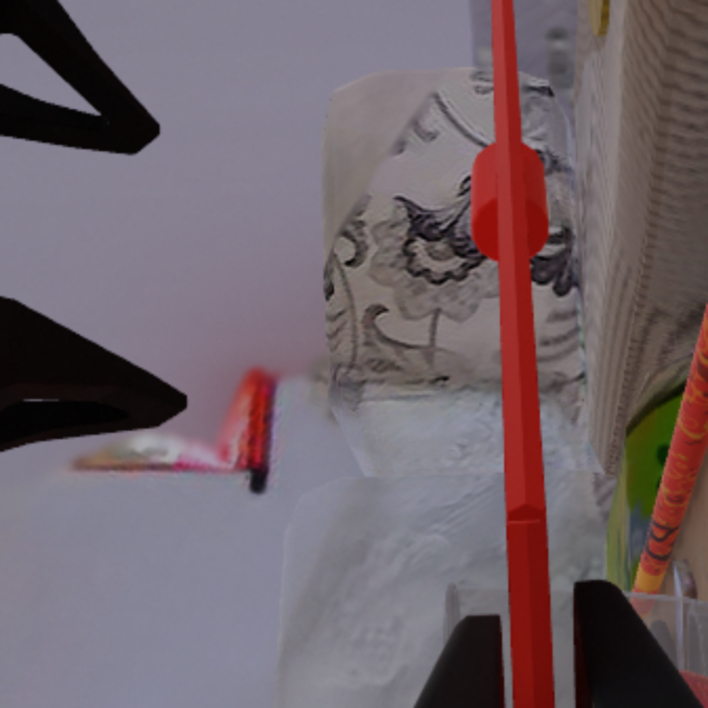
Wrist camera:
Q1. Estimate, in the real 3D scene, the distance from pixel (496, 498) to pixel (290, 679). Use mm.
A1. Approx. 366 millimeters

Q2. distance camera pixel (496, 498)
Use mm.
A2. Approx. 1987 millimeters

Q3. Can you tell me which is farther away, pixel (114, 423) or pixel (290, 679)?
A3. Pixel (290, 679)

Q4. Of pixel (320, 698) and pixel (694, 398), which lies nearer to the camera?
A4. Pixel (694, 398)

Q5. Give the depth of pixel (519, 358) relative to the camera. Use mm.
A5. Approx. 101 millimeters

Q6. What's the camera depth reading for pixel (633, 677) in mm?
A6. Approx. 88 millimeters

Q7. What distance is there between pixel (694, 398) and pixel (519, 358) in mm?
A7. Approx. 369 millimeters

